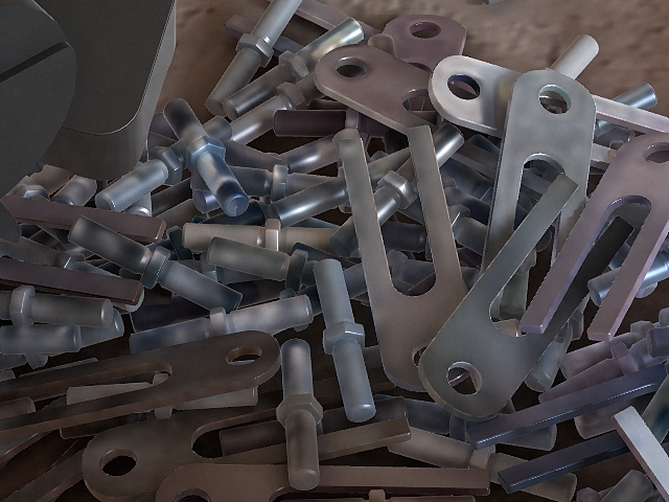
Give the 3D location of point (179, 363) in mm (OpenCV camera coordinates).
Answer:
(-42, 30, 723)

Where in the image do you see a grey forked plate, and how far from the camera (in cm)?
(511,357), 72.0 cm

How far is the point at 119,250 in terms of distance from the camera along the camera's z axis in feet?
2.432

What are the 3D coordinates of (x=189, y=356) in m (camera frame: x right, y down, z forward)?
(-0.039, 0.028, 0.725)

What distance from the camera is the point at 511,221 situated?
75.0cm

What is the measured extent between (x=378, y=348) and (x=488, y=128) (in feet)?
0.255

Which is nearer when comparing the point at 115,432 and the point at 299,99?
the point at 115,432

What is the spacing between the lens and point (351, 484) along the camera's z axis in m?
0.700

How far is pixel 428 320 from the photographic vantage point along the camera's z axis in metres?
0.728

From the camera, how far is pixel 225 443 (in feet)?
2.360

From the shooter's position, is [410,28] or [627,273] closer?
[627,273]

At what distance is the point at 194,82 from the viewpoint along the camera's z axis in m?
0.843

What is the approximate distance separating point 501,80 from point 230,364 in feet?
0.418

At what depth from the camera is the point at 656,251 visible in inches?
29.01

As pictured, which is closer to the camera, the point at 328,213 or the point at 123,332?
the point at 123,332

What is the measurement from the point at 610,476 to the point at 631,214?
91 millimetres

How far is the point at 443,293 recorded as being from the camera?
0.733m

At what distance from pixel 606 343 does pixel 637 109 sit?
8.7 cm
